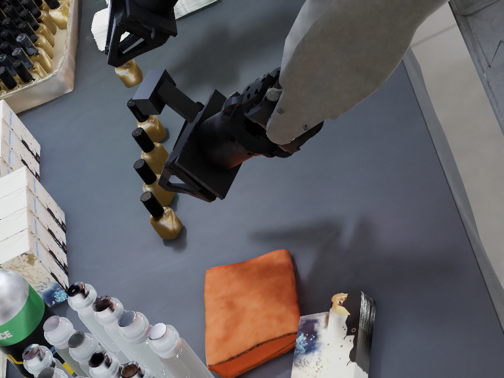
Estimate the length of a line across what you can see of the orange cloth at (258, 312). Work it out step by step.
Real size: about 10.3 cm
Edges: (205, 322), (299, 306)
Size in pixels = sqrt((299 - 205)^2 + (322 - 306)^2) = 95 px
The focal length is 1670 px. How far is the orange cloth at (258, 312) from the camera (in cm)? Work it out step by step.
Depth = focal length * real size / size in pixels = 1670 * 10.3 / 95 = 181.1 cm
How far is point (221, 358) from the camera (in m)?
1.707
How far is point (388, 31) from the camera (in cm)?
154.9
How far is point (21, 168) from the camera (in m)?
1.983
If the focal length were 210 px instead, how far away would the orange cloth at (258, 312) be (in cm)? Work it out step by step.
Depth = focal length * real size / size in pixels = 210 * 10.3 / 95 = 22.8 cm
